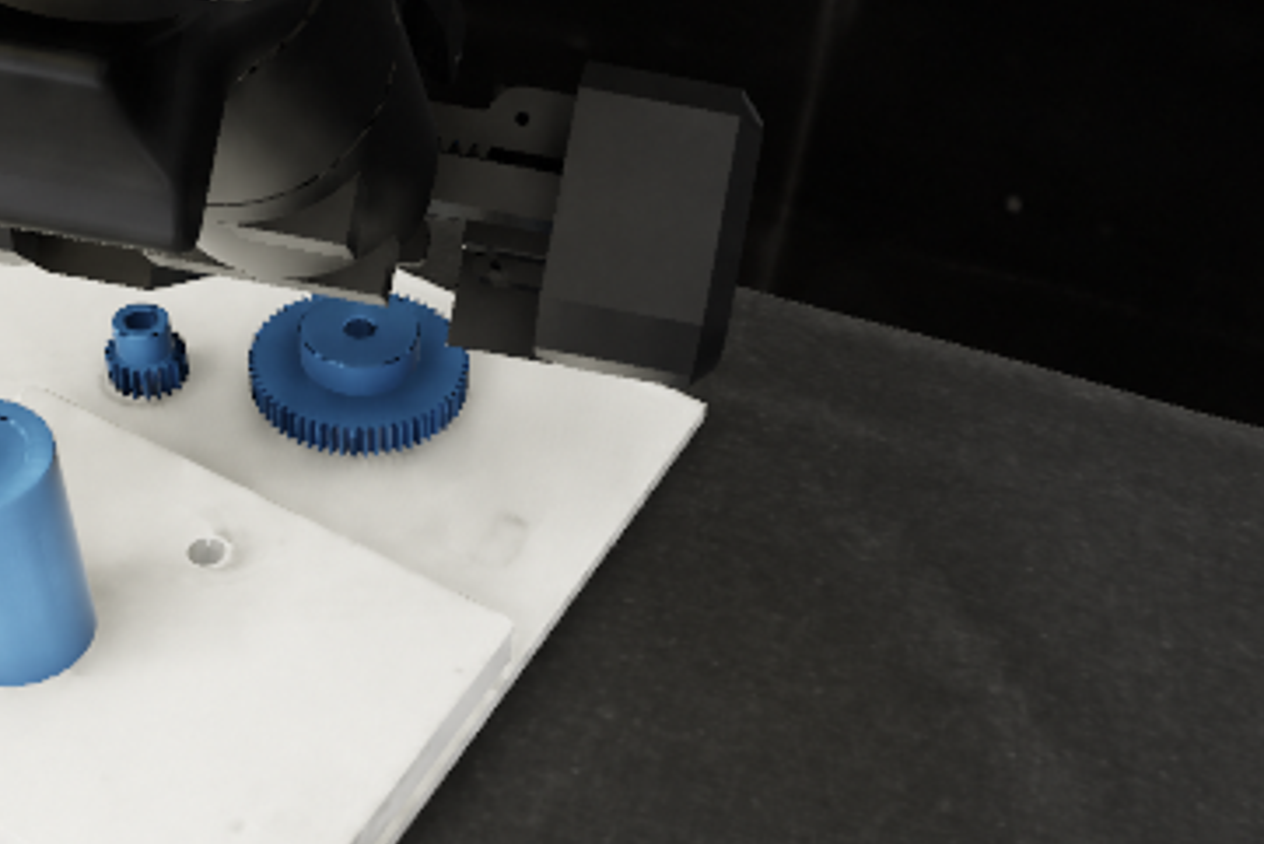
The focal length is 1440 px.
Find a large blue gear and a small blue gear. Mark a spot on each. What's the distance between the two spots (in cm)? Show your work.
Large blue gear: pixel (299, 358), depth ≈ 40.9 cm
Small blue gear: pixel (155, 355), depth ≈ 39.8 cm
Difference across the image ≈ 3.7 cm
Depth difference = 40.9 - 39.8 = 1.1 cm
Total distance = √(difference across the image² + depth difference²) = √(3.7² + 1.1²) = 3.9 cm
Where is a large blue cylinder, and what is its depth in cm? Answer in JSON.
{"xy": [8, 537], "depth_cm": 28.7}
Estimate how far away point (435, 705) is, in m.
0.33
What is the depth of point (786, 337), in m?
0.47
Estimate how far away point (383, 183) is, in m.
0.26
